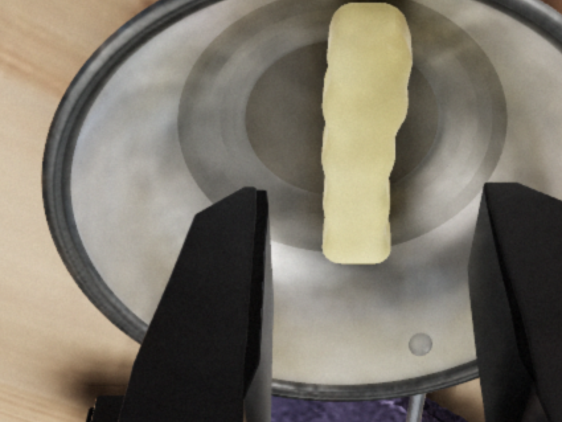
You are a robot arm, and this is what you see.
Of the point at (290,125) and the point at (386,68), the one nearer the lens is the point at (386,68).
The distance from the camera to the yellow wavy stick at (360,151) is 15 centimetres.
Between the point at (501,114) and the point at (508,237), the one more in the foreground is the point at (508,237).
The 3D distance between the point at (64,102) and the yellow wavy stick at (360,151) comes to 5 centimetres.
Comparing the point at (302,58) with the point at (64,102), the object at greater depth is the point at (302,58).
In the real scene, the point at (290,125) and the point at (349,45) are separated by 3 centimetres, point to point.
